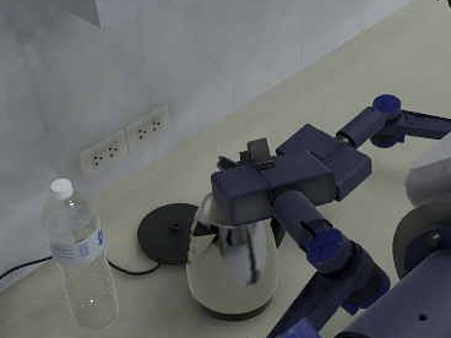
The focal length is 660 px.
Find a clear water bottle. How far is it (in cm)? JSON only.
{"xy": [86, 281], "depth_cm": 105.9}
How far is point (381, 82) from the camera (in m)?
1.64
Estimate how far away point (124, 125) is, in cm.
138.9
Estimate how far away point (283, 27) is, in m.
1.59
